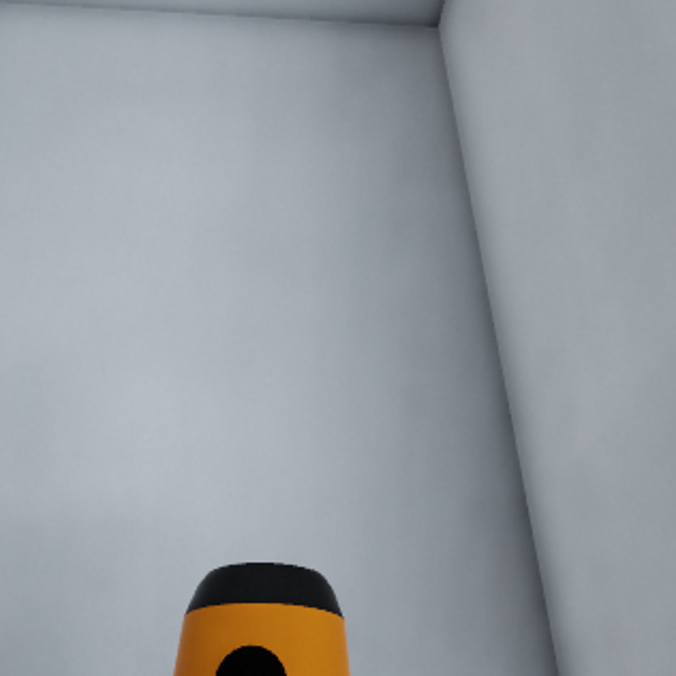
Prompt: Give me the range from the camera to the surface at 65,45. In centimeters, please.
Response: 32.6 cm

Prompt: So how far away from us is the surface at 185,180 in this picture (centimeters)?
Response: 28.3 cm

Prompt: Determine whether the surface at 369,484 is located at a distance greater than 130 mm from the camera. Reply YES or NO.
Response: YES

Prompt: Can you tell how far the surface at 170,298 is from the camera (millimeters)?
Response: 247 mm

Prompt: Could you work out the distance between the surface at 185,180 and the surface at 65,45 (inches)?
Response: 3.9 in

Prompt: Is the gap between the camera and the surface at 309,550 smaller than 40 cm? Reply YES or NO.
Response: YES

